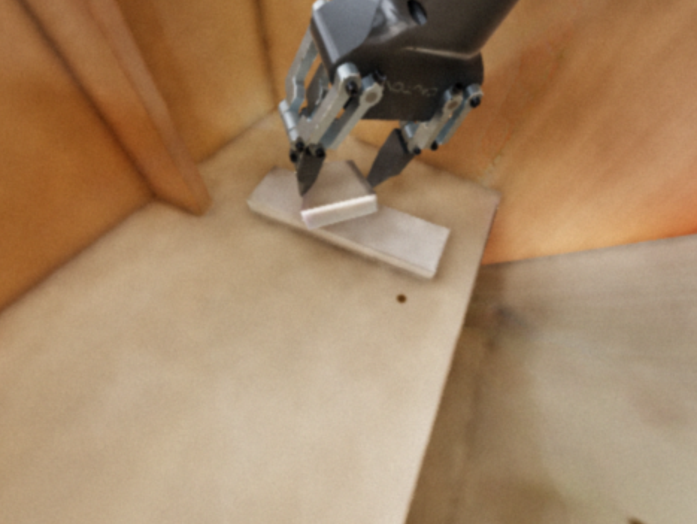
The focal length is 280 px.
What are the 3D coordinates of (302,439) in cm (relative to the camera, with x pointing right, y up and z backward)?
(-2.7, -11.2, -16.5)

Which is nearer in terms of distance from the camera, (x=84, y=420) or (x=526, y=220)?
(x=84, y=420)

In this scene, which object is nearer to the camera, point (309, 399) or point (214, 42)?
point (309, 399)

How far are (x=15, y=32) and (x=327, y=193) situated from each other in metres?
0.181

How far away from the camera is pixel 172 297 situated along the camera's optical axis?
222mm

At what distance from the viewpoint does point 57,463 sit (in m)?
0.158

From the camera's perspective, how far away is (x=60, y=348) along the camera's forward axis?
197mm

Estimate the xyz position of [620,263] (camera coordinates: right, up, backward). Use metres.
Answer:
(0.289, -0.005, -0.268)

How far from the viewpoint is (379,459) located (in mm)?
158

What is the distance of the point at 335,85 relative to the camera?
128 millimetres

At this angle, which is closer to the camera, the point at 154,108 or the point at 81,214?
the point at 154,108

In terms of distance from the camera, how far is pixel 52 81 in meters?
0.202

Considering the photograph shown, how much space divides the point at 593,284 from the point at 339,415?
294mm

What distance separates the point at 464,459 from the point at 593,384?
130 mm

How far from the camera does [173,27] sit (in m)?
0.253

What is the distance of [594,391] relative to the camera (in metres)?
0.203

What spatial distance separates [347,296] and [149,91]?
0.181 m

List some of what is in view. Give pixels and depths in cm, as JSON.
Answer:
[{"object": "wooden block", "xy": [347, 188], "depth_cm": 23.0}]
